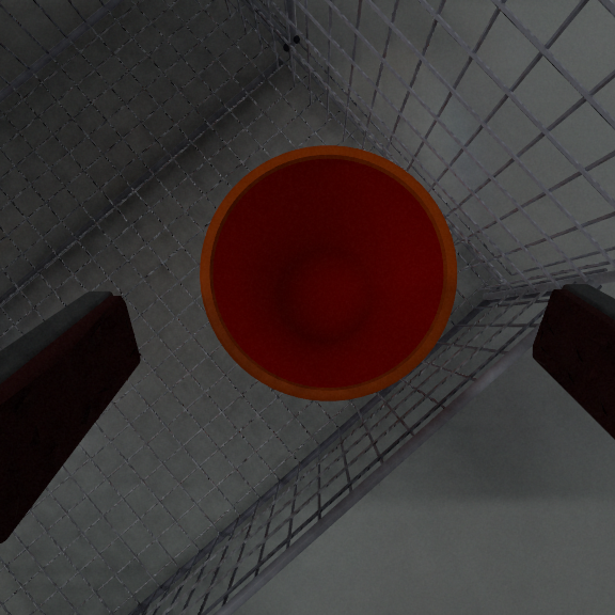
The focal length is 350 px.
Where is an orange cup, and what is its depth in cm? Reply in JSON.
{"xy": [306, 229], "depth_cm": 15.1}
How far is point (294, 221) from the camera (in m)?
0.139
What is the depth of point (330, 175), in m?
0.108
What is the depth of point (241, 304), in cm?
12.3
